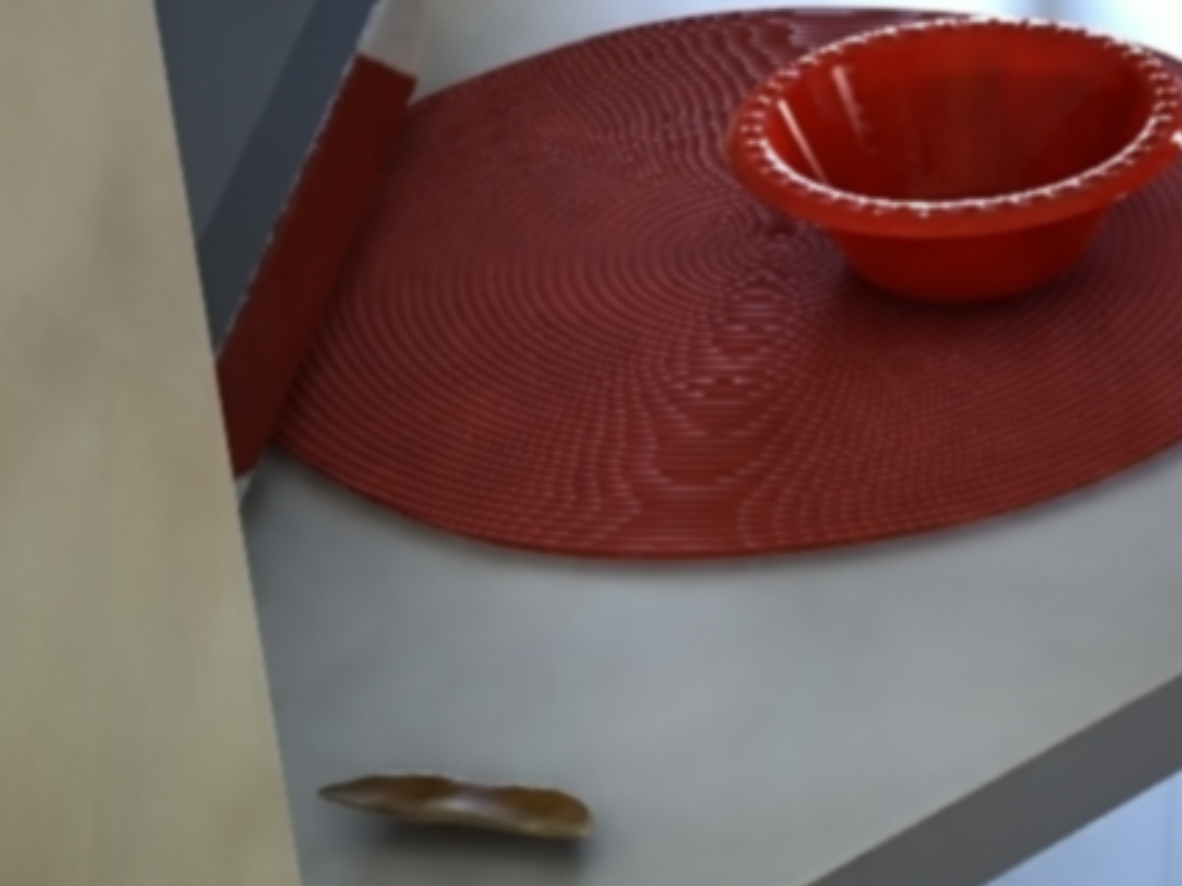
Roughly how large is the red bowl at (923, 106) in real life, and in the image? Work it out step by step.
Physical size ≈ 14.1 cm
Edges: (728, 160), (1173, 160)
Apparent size = 1173 - 728 = 445 px
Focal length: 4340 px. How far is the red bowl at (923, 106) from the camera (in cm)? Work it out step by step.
Depth = focal length · physical size / apparent size = 4340 · 14.1 / 445 = 137.5 cm
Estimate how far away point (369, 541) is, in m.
1.285
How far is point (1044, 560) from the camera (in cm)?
124.5
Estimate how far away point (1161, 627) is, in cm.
120.9
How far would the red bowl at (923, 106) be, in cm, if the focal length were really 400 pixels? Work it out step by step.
Depth = focal length · physical size / apparent size = 400 · 14.1 / 445 = 12.7 cm
